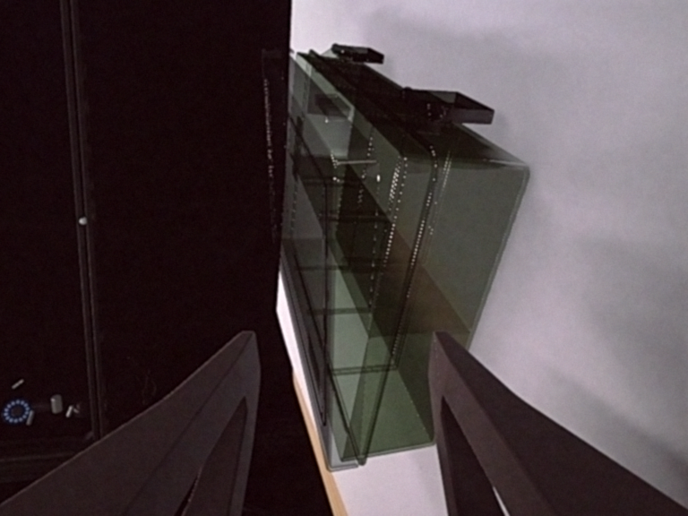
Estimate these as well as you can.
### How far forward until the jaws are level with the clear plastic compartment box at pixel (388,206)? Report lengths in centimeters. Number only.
13.8

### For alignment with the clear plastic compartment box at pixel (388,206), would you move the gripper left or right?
right

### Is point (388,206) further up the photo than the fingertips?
yes

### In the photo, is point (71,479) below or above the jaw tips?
below

